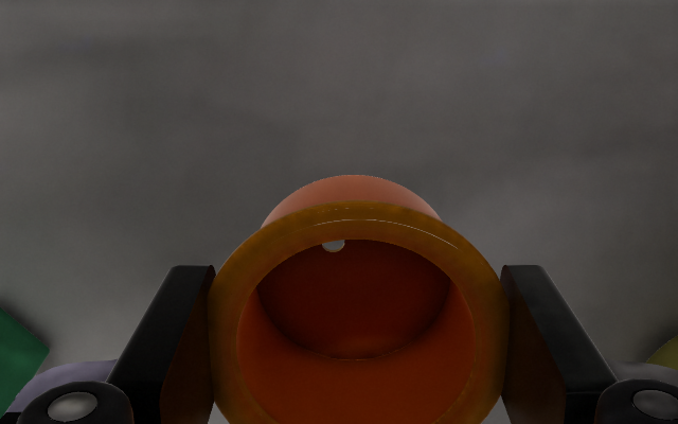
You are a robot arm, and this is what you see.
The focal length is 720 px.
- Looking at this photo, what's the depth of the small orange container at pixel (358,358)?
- 14.9cm or so.
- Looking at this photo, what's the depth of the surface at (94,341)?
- 22.5cm or so.
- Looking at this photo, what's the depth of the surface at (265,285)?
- 14.3cm or so.
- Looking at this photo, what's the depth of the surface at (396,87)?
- 19.7cm or so.
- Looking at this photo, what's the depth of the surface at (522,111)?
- 20.0cm or so.
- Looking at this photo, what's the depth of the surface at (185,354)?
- 9.8cm or so.
